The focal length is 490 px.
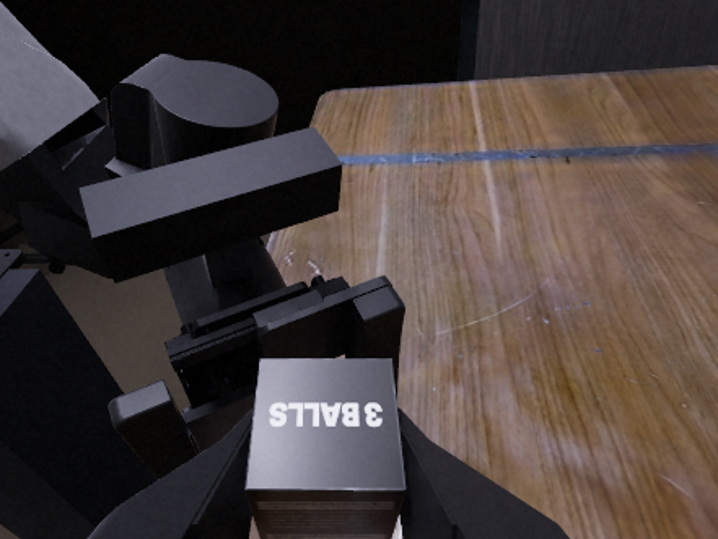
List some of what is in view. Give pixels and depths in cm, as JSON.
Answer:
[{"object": "golf ball box", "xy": [349, 495], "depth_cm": 13.4}]

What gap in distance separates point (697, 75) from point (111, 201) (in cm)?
76.1

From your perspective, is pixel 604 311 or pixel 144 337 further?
pixel 144 337

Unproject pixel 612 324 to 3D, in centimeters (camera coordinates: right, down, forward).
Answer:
(18.2, 4.0, 37.0)

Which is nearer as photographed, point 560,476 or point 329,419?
point 329,419

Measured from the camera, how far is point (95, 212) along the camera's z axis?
6.18 inches

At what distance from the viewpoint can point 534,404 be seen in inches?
12.83

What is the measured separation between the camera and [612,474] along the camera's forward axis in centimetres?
29.0

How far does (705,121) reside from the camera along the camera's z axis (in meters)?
0.576

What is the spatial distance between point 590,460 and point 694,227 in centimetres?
25.9

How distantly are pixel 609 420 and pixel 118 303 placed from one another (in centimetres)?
172.1

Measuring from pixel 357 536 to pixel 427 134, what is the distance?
52.5 centimetres

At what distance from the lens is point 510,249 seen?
0.439 m

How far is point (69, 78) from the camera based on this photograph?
25.0 cm

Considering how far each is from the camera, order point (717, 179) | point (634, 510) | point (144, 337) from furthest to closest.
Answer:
point (144, 337), point (717, 179), point (634, 510)

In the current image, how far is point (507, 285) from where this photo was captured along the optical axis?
16.03 inches

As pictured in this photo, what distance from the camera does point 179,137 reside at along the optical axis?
0.664 ft

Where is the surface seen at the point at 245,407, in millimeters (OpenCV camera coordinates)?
(-56, 66, 234)
